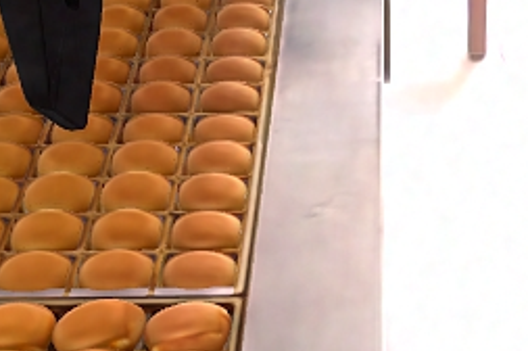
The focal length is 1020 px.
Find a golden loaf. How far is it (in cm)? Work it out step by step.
Pixel: (228, 195)
Endpoints: (177, 192), (246, 192)
Size in pixels = 246 - 177 = 69 px
Actual size ~ 5.9 cm
Depth = focal length * actual size / size in pixels = 1020 * 5.9 / 69 = 87.2 cm
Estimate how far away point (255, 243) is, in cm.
83.4
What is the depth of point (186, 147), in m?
0.928
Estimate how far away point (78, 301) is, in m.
0.783
